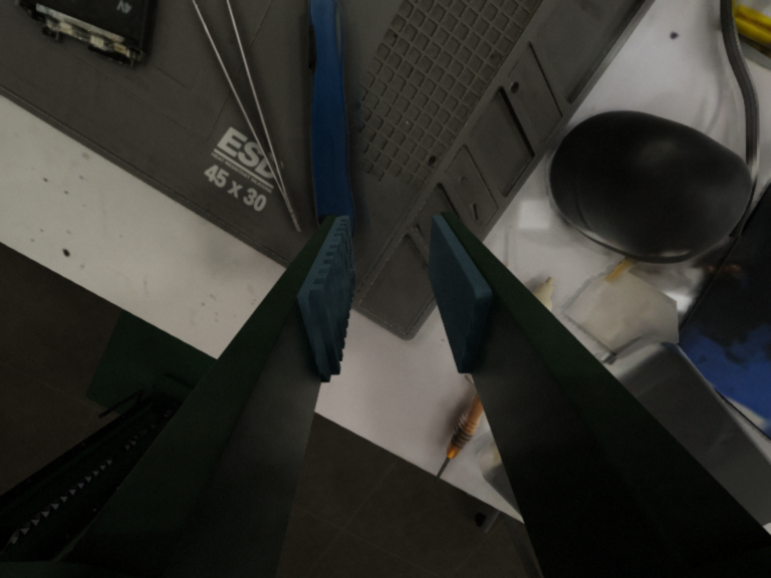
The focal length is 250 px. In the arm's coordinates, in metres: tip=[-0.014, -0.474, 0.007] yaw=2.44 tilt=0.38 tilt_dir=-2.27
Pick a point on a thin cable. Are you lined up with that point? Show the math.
Thin cable: pixel (733, 51)
Spot straight below the gripper: (388, 242)
Gap right in the picture ≈ 0.189 m
Gap up in the picture ≈ 0.094 m
Picture right, in the arm's axes = (cos(yaw), sin(yaw)) = (cos(2.44), sin(2.44)) = (-0.764, 0.645)
Picture up, in the arm's axes = (-sin(yaw), cos(yaw)) = (-0.645, -0.764)
Move = gap right · picture right + gap up · picture up = 0.189 · (-0.764, 0.645) + 0.094 · (-0.645, -0.764) = (-0.205, 0.050) m
Target = tip + move = (-0.014, -0.474) + (-0.205, 0.050) = (-0.219, -0.424) m
Length of the move = √((-0.205)² + 0.050²) = 0.211 m
Lined up (within 0.02 m)? 0.211 ≥ 0.02, so no
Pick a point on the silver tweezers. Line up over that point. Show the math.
Silver tweezers: pixel (284, 187)
Spot straight below the gripper: (388, 242)
Gap right in the picture ≈ -0.061 m
Gap up in the picture ≈ 0.035 m
Picture right, in the arm's axes = (cos(yaw), sin(yaw)) = (cos(2.44), sin(2.44)) = (-0.764, 0.645)
Picture up, in the arm's axes = (-sin(yaw), cos(yaw)) = (-0.645, -0.764)
Move = gap right · picture right + gap up · picture up = -0.061 · (-0.764, 0.645) + 0.035 · (-0.645, -0.764) = (0.024, -0.066) m
Target = tip + move = (-0.014, -0.474) + (0.024, -0.066) = (0.010, -0.540) m
Length of the move = √(0.024² + (-0.066)²) = 0.070 m
Lined up before moving (within 0.02 m)? 0.070 ≥ 0.02, so no
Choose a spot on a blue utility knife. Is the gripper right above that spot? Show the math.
Blue utility knife: pixel (327, 161)
Spot straight below the gripper: (388, 242)
Gap right in the picture ≈ -0.032 m
Gap up in the picture ≈ 0.046 m
Picture right, in the arm's axes = (cos(yaw), sin(yaw)) = (cos(2.44), sin(2.44)) = (-0.764, 0.645)
Picture up, in the arm's axes = (-sin(yaw), cos(yaw)) = (-0.645, -0.764)
Move = gap right · picture right + gap up · picture up = -0.032 · (-0.764, 0.645) + 0.046 · (-0.645, -0.764) = (-0.005, -0.056) m
Target = tip + move = (-0.014, -0.474) + (-0.005, -0.056) = (-0.019, -0.530) m
Length of the move = √((-0.005)² + (-0.056)²) = 0.056 m
Lined up (within 0.02 m)? 0.056 ≥ 0.02, so no
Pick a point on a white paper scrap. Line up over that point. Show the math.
White paper scrap: pixel (632, 318)
Spot straight below the gripper: (388, 242)
Gap right in the picture ≈ 0.163 m
Gap up in the picture ≈ -0.056 m
Picture right, in the arm's axes = (cos(yaw), sin(yaw)) = (cos(2.44), sin(2.44)) = (-0.764, 0.645)
Picture up, in the arm's axes = (-sin(yaw), cos(yaw)) = (-0.645, -0.764)
Move = gap right · picture right + gap up · picture up = 0.163 · (-0.764, 0.645) + (-0.056) · (-0.645, -0.764) = (-0.088, 0.148) m
Target = tip + move = (-0.014, -0.474) + (-0.088, 0.148) = (-0.102, -0.326) m
Length of the move = √((-0.088)² + 0.148²) = 0.172 m
Lined up before moving (within 0.02 m)? 0.172 ≥ 0.02, so no
